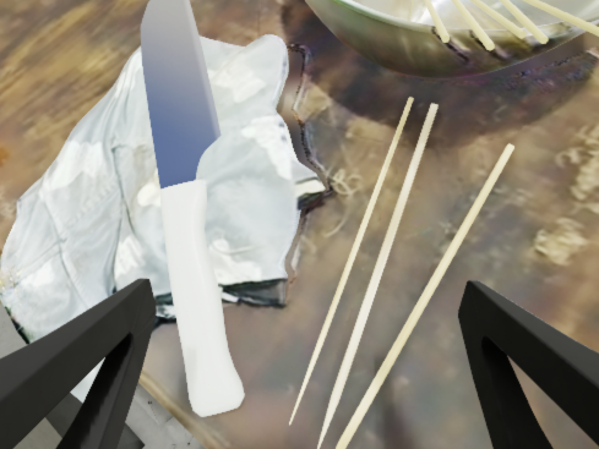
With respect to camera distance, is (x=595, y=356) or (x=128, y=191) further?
(x=128, y=191)

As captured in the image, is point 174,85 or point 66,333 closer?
point 66,333

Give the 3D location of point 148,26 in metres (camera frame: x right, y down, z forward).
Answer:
(-0.096, -0.127, 0.239)

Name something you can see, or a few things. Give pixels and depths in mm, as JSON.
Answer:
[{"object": "thin wooden skewer", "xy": [428, 124], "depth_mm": 259}, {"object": "kitchen knife", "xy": [161, 29], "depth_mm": 238}]

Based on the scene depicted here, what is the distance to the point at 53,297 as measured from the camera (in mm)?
240

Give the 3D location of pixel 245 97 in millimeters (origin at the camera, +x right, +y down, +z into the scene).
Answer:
(-34, -80, 237)

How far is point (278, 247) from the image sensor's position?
0.225 meters

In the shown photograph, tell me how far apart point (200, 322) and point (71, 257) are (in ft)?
0.314

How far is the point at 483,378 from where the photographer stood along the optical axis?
0.101 meters

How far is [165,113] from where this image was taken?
230 mm

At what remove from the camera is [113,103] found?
0.260m

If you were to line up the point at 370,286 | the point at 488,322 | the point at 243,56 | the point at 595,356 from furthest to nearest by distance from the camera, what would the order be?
the point at 243,56, the point at 370,286, the point at 488,322, the point at 595,356

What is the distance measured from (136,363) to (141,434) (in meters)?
0.528

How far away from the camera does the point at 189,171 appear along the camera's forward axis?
0.225 metres

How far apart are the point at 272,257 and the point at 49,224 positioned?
145 millimetres

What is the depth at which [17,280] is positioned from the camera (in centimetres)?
24.5

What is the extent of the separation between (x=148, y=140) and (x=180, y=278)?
9.2 cm

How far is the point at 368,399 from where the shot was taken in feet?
0.680
